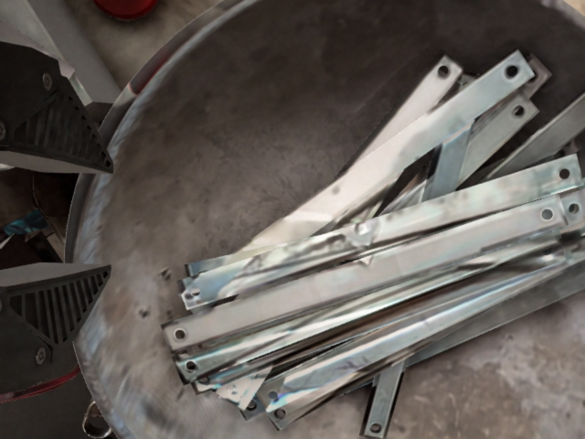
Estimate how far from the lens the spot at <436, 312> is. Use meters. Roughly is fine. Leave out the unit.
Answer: 0.33
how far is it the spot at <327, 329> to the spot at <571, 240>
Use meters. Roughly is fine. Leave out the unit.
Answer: 0.15
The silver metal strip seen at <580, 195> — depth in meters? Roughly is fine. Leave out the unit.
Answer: 0.30
